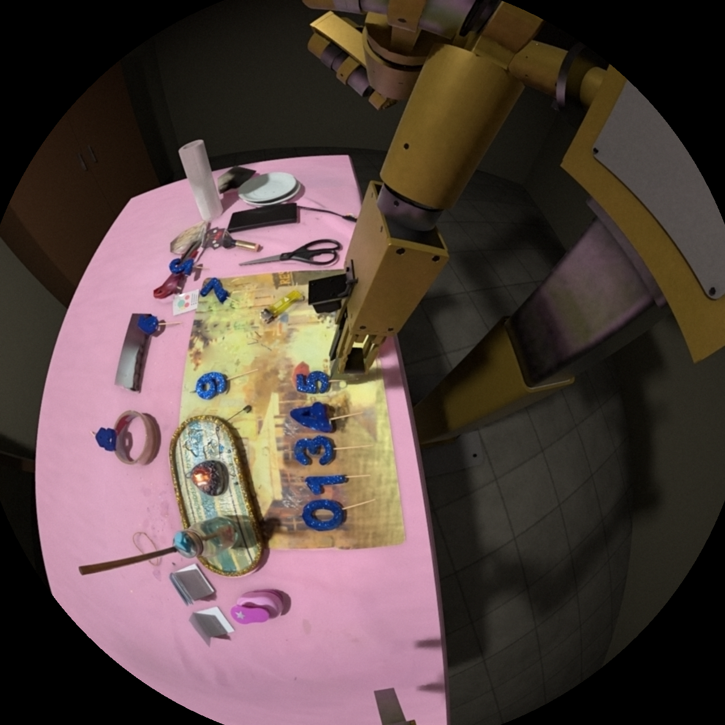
the white paper towel roll at column 187, row 153 distance from viewpoint (cm):
35.3
Euclidean the scissors at column 296, row 257–the pink star paper punch at column 262, row 603 (cm):
57.3
straight-line distance the glass bottle at column 216, row 534 to the white paper towel roll at column 187, row 153 (cm):
68.5
direct distance the spot at column 581, row 313–the spot at column 383, row 499 (cm):
37.6
estimated depth of the pink star paper punch at column 262, row 603 (cm):
22.7
